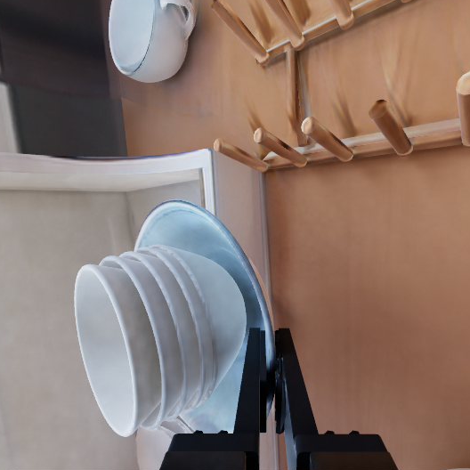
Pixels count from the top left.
Prompt: Sideways and up-down adjustment to point the claw at the wooden plate rack @ x=419, y=137, in millimeters?
Response: right: 104, then up: 133

Prompt: Question for the scene: gripper goes 70mm ahead in its facing direction — is the white teacup @ x=158, y=46 still beyond it?
Response: Yep

Prompt: How far left/right must the TCP travel to sit in line with the white teacup @ x=158, y=46, in millimeters?
Response: left: 117

Prompt: How far does the hand need to go straight ahead to be even with the wooden plate rack @ x=419, y=137, in millimeters? Just the number.
Response: 44

